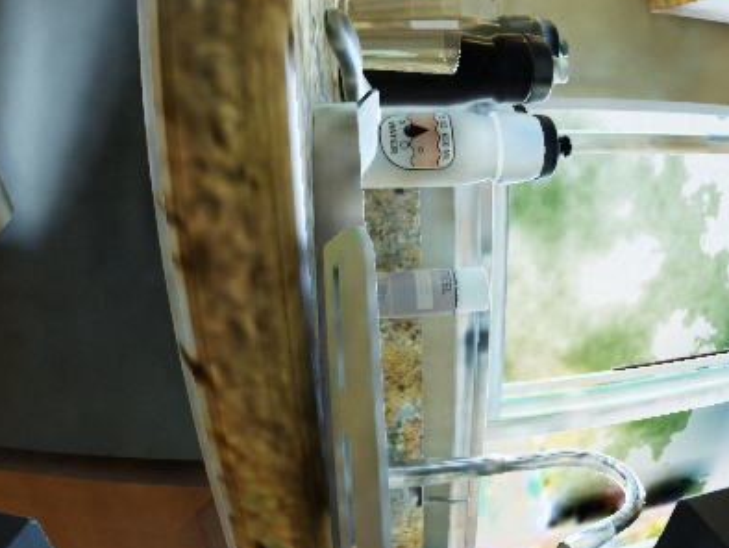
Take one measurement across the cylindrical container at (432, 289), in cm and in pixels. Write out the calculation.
True size: about 5.9 cm
Edge pixels: (431, 268), (434, 314)
Size in the image = sqrt((434 - 431)^2 + (314 - 268)^2) = 46 px
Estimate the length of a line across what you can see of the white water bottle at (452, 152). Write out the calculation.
True size: about 7.4 cm
Edge pixels: (452, 111), (453, 186)
Size in the image = sqrt((453 - 452)^2 + (186 - 111)^2) = 75 px
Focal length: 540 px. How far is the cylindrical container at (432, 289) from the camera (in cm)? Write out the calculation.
Depth = focal length * true size / size in the image = 540 * 5.9 / 46 = 69.3 cm
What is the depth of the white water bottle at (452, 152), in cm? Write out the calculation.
Depth = focal length * true size / size in the image = 540 * 7.4 / 75 = 53.3 cm
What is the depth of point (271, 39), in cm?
9.5
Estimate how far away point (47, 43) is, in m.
0.14
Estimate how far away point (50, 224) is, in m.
0.15
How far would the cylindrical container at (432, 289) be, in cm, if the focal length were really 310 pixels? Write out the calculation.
Depth = focal length * true size / size in the image = 310 * 5.9 / 46 = 39.8 cm
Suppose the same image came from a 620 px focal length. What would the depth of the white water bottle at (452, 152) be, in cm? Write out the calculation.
Depth = focal length * true size / size in the image = 620 * 7.4 / 75 = 61.2 cm
